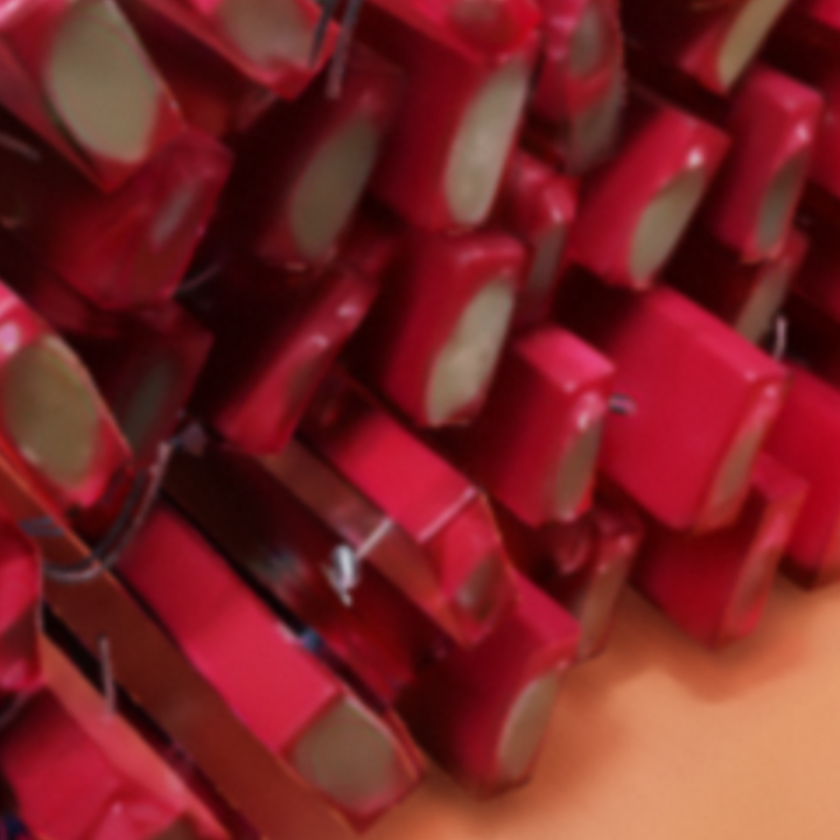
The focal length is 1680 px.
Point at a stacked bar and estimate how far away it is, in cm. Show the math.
Location: (386, 512)
Edges: (339, 591), (444, 459)
Size in pixels = √((444 - 339)² + (591 - 459)²) = 169 px
True size ≈ 3.0 cm
Distance = focal length · true size / size in pixels = 1680 · 3.0 / 169 = 29.8 cm
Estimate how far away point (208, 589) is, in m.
0.276
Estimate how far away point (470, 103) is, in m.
0.274
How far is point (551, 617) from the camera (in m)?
0.330
